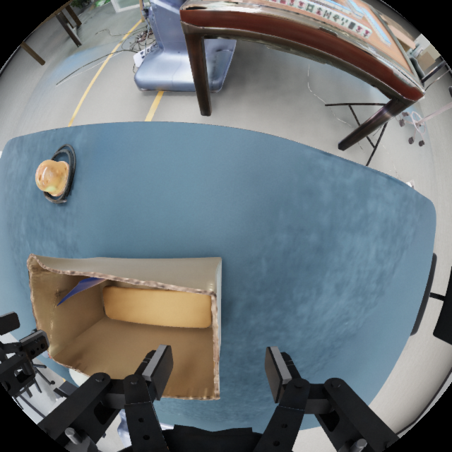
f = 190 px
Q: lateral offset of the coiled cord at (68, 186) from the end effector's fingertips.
30.4 cm to the left
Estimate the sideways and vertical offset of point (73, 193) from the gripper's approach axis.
29.9 cm to the left / 16.0 cm up
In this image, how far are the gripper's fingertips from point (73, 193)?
Approximately 38.2 cm
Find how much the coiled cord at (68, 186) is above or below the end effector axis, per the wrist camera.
17.4 cm up
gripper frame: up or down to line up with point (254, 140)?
Up
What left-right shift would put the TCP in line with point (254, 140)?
5.3 cm to the right
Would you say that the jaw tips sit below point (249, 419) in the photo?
No
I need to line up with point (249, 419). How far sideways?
6.3 cm to the right
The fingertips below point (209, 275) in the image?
Yes
